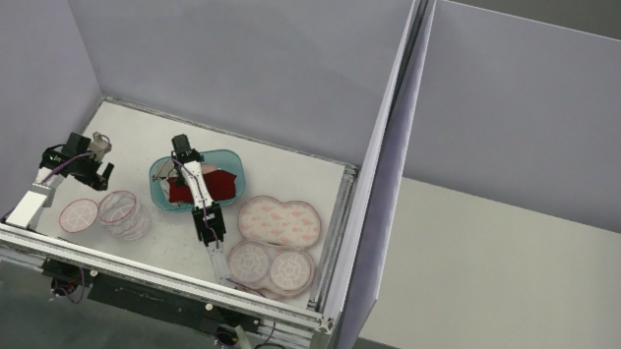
Q1. The tulip print case seen at (264, 228) is less than 0.9 m from camera, true? Return a boolean.
A1. false

Q2. Looking at this photo, what's the depth of the white mesh laundry bag seen at (122, 224)? A rough figure will do. Use a full sentence.
A2. The depth at the white mesh laundry bag seen at (122, 224) is 2.0 m.

Q3. Point (500, 241) is how far from the camera? A rough figure will do. Use a full sentence.
A3. As far as I can tell, point (500, 241) is 2.2 m from the camera.

Q4. Depth-wise, point (522, 83) or point (617, 291): which comes first? Use a full sentence.
A4. From the camera's viewpoint, the closer of point (522, 83) and point (617, 291) is point (522, 83).

Q5. camera to point (99, 306) distance pls
A rough figure will do. Tell me briefly.
A5. The distance from the camera to point (99, 306) is 1.9 m.

Q6. what depth is point (171, 315) at
A rough figure will do. Tell me briefly.
A6. The z-distance from the camera to point (171, 315) is 1.9 m.

